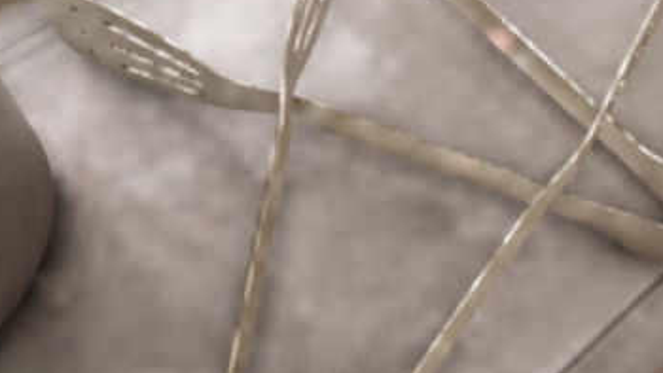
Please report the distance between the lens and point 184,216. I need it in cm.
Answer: roughly 32.3 centimetres
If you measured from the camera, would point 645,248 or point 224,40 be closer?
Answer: point 645,248
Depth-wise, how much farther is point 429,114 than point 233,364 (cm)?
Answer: roughly 8.1 centimetres
